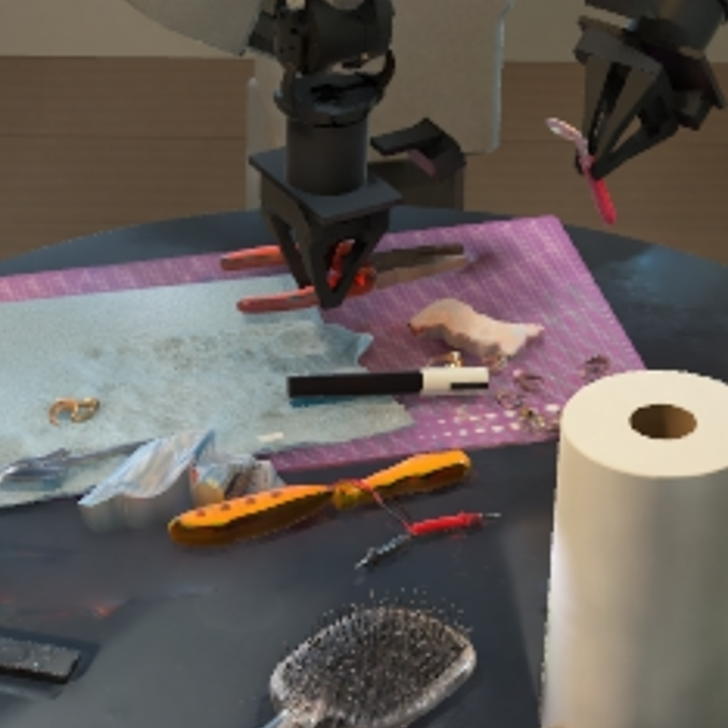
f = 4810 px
Prompt: Am I right that the paper towel roll at column 692, row 539 is closer to the camera than the light blue towel at column 138, row 350, or not?
Response: Yes.

Prompt: Range to the blue striped cloth at column 185, row 483? A rough figure will do. Don't use digits.
Response: Three hundred twenty-five centimetres.

Prompt: What's the camera depth reading for the spot at pixel column 350, row 365? A rough figure will do. Don't use digits.
Response: Three hundred forty-three centimetres.

Prompt: Depth of the paddle hairbrush at column 356, row 689 from the viewer? A rough figure will do. Don't use digits.
Response: Three hundred six centimetres.

Prompt: If I'm looking through this camera, how far away is the spot at pixel column 589, row 480? A rough figure will do. Don't use digits.
Response: Two hundred ninety-two centimetres.

